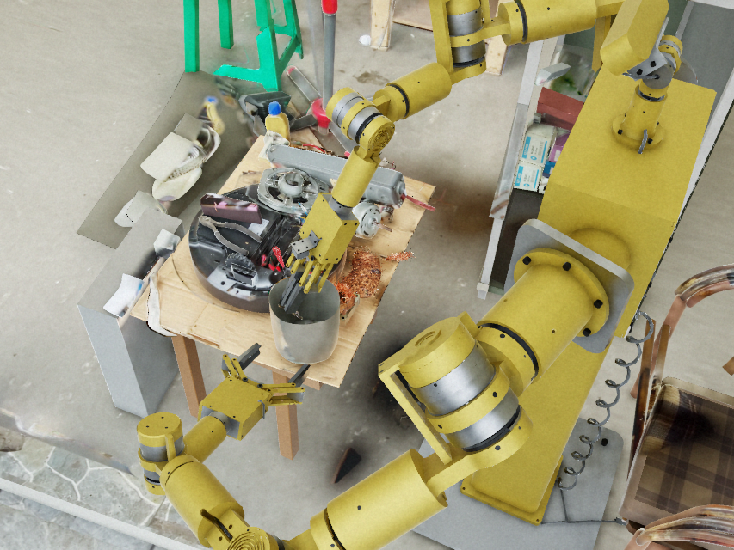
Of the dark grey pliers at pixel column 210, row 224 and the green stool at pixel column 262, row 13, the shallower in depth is the dark grey pliers.
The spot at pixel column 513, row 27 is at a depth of 4.7 ft.
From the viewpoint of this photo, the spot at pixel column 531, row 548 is 6.0 ft away.
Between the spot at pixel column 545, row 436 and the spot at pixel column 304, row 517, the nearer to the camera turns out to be the spot at pixel column 545, row 436.
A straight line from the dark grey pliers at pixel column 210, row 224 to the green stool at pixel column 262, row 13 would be 3.5 ft long.
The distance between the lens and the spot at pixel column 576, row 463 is 6.5 ft.
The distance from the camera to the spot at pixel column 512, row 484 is 6.0 ft.
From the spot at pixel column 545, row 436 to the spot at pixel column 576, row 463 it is 1.3 ft.
